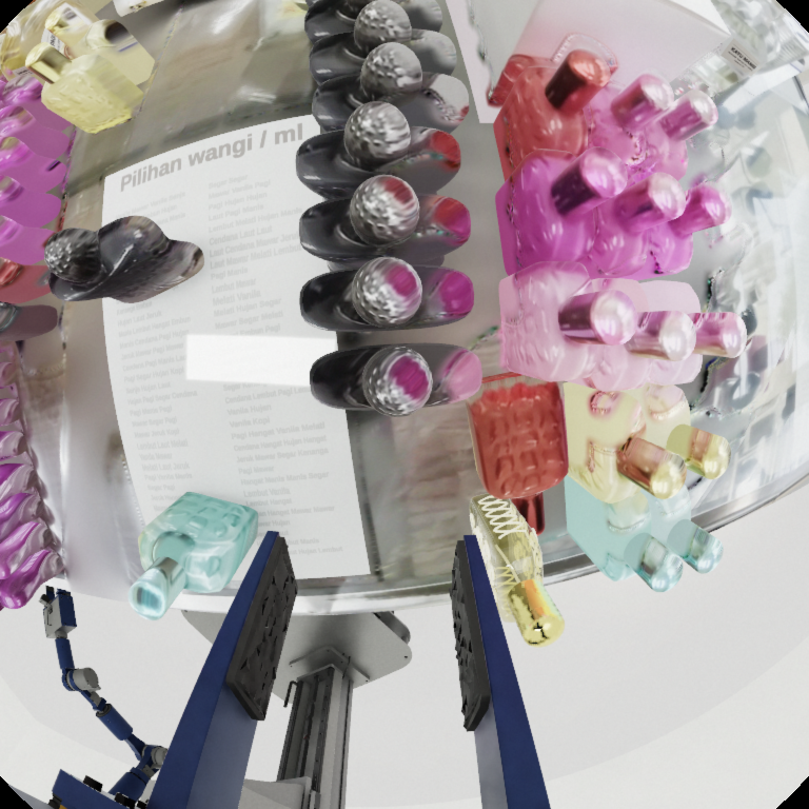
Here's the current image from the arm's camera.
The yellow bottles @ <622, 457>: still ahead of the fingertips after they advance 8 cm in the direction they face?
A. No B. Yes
A. No

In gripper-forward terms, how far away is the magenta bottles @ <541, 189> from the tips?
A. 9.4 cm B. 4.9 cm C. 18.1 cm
A. 9.4 cm

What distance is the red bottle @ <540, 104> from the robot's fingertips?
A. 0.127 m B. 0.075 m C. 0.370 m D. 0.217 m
D. 0.217 m

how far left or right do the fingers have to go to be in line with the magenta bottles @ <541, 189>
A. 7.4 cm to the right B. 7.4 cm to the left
A. 7.4 cm to the right

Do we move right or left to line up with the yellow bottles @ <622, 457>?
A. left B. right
B. right

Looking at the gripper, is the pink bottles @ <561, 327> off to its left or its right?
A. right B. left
A. right

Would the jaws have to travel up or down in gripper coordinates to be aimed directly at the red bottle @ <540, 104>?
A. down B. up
B. up

